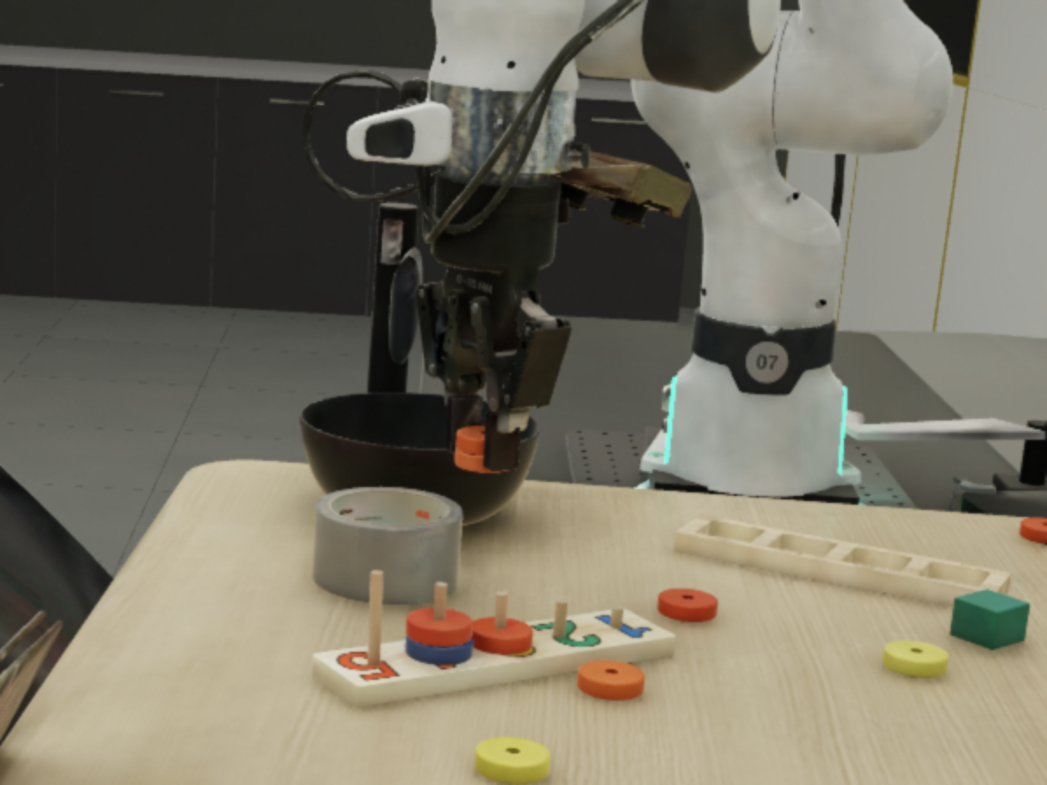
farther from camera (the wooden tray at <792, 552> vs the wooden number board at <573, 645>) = the wooden tray
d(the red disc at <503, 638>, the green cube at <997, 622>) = 31 cm
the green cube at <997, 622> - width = 5 cm
